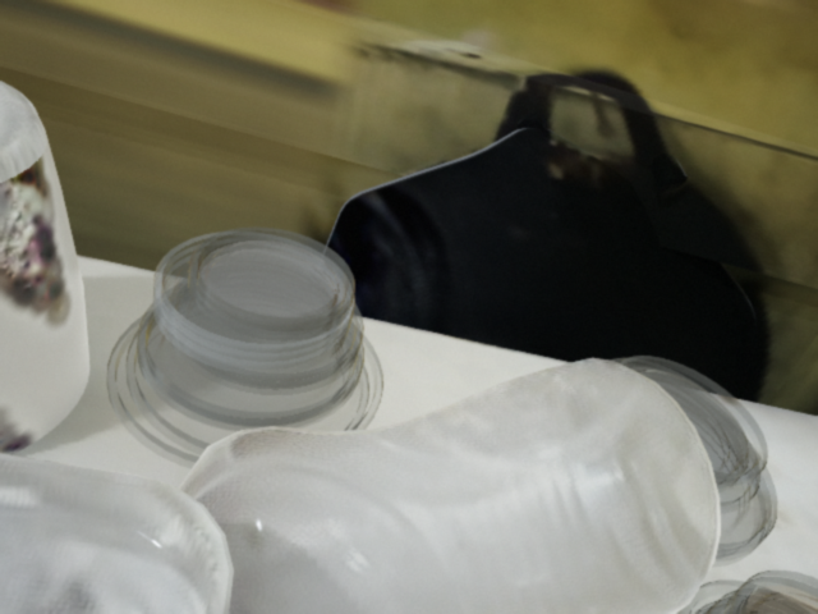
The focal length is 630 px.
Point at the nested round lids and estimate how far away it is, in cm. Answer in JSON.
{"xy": [262, 282], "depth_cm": 18.1}
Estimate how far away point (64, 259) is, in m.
0.156
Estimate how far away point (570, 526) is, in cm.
13.0
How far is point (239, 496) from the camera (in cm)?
11.6
